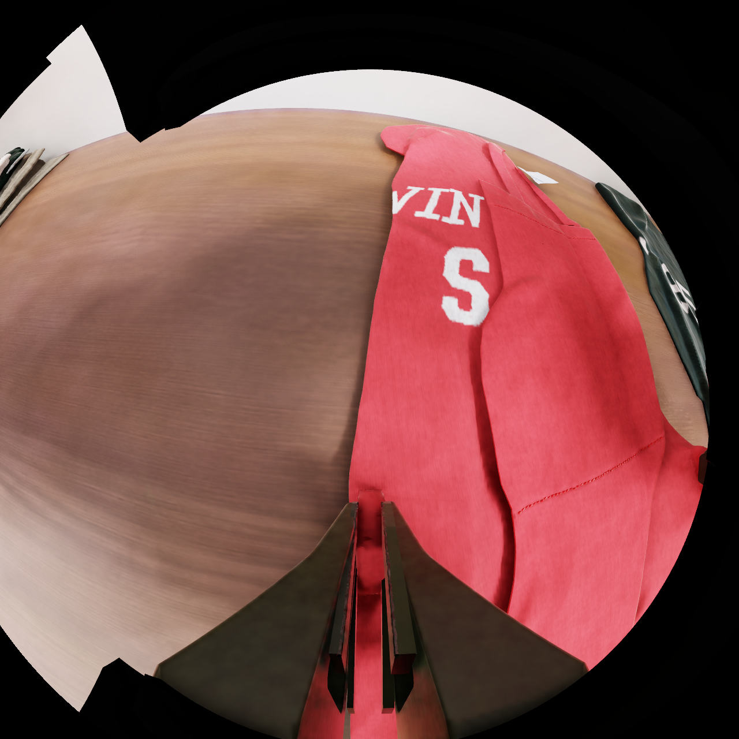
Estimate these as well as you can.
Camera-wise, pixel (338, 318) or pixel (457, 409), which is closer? Pixel (457, 409)
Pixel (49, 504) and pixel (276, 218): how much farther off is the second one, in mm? 85 mm
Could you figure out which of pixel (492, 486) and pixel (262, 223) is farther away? Pixel (262, 223)
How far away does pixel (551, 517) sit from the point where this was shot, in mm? 100 mm
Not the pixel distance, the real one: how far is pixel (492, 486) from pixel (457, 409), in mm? 34 mm
